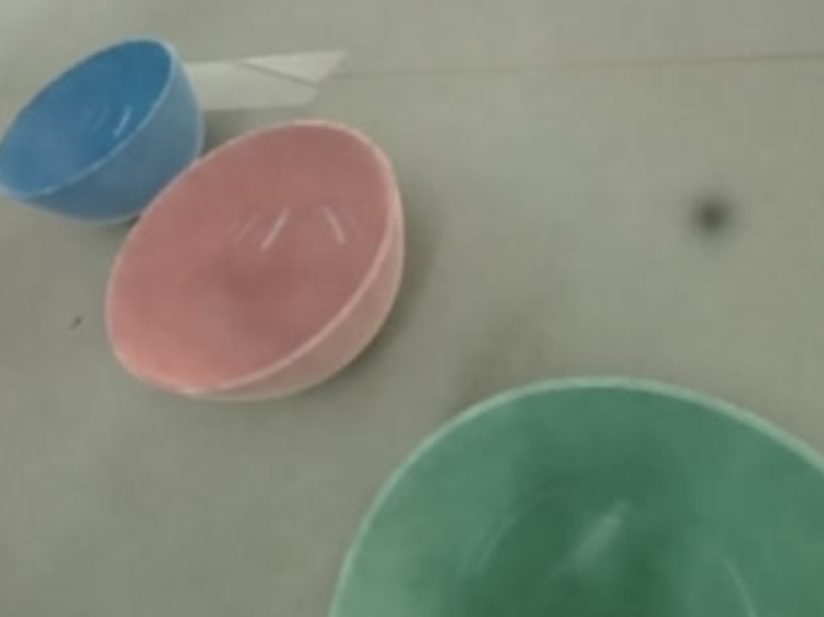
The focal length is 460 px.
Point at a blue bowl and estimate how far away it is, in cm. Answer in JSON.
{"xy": [117, 113], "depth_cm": 33.5}
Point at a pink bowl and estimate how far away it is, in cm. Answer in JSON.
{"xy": [232, 266], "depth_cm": 24.4}
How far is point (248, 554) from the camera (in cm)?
19.1
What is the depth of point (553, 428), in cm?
14.1
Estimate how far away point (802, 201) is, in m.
0.188
